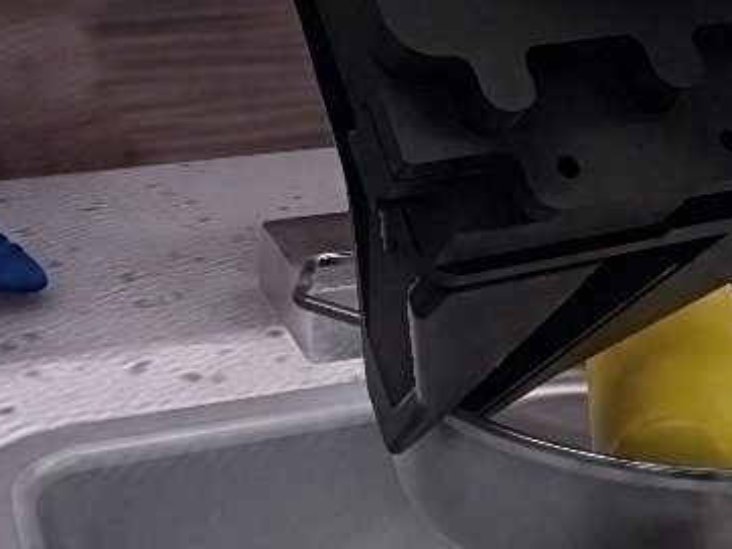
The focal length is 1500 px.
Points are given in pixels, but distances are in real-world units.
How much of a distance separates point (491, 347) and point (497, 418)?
9.9cm

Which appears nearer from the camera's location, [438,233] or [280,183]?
[438,233]

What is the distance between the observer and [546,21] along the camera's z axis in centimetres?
14.5

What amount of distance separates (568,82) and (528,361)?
0.221ft

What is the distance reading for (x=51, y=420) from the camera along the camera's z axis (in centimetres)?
31.4

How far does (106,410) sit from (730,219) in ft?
0.600

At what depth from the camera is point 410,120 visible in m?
0.142

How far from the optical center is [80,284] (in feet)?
1.261

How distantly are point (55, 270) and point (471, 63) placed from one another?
0.886 feet

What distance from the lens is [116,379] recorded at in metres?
0.332

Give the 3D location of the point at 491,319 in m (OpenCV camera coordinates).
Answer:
(0.015, 0.005, 0.173)

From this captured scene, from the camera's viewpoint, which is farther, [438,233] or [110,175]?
[110,175]

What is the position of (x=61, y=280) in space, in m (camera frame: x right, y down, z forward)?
(-0.078, 0.001, 0.387)

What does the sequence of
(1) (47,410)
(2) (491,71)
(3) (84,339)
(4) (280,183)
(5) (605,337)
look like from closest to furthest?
(2) (491,71)
(5) (605,337)
(1) (47,410)
(3) (84,339)
(4) (280,183)

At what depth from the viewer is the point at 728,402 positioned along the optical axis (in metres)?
0.227

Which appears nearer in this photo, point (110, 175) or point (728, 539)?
point (728, 539)

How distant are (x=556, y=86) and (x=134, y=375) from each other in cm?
20.1

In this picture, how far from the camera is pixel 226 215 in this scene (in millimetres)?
432

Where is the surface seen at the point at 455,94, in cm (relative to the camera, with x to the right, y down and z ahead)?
(0.9, -1.8, 14.4)

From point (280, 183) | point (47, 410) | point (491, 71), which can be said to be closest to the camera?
point (491, 71)

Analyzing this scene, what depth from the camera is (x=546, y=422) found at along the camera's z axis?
28.3 cm

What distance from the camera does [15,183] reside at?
1.520 ft

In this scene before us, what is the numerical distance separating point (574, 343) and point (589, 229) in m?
0.046
